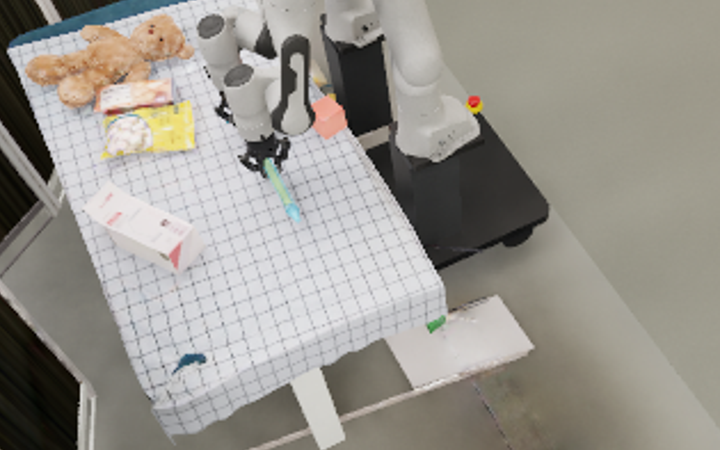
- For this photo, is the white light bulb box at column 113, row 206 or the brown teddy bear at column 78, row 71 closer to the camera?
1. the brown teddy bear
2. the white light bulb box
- 2
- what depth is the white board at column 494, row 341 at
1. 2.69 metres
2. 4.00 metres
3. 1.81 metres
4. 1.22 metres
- 1
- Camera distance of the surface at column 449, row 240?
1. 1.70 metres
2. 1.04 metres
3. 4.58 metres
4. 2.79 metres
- 4
